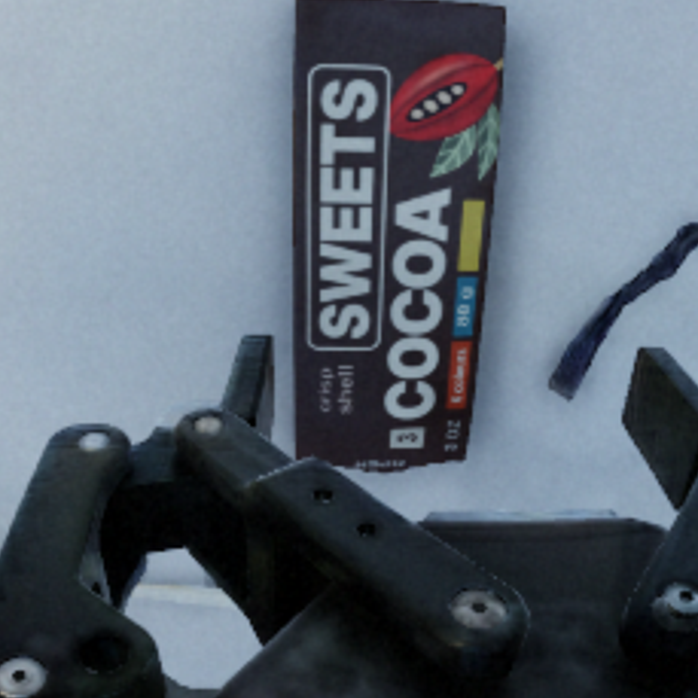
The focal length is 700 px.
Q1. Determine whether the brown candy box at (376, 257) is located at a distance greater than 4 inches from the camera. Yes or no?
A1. Yes.

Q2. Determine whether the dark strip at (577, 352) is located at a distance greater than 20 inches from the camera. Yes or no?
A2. No.

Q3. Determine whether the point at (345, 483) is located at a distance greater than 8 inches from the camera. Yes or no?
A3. No.

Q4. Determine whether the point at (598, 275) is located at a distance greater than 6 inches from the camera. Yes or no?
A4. Yes.

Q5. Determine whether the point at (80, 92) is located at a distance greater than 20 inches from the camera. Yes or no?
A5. No.

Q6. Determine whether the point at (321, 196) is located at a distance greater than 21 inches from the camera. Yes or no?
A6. No.

